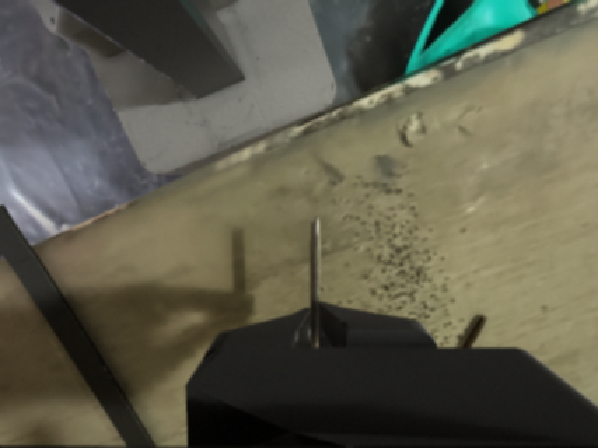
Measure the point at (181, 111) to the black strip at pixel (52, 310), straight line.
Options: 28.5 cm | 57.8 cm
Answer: 57.8 cm
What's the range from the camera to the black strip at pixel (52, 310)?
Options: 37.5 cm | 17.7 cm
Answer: 17.7 cm
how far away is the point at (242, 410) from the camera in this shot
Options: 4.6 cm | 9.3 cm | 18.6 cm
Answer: 4.6 cm
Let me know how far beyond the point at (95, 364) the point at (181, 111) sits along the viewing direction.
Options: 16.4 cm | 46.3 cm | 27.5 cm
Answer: 46.3 cm
